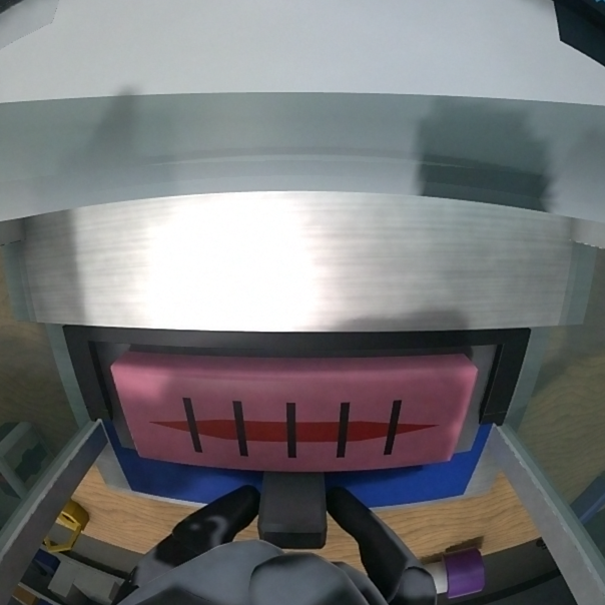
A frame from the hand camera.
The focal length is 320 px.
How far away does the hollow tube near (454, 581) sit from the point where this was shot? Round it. About 14 centimetres.
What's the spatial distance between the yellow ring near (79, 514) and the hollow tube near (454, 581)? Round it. About 26 centimetres.
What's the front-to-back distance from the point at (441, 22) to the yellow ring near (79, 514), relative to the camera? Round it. About 7 centimetres.
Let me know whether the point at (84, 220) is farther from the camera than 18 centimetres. No.
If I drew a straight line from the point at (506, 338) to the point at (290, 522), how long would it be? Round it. About 9 centimetres.
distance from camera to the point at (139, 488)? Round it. About 13 centimetres.
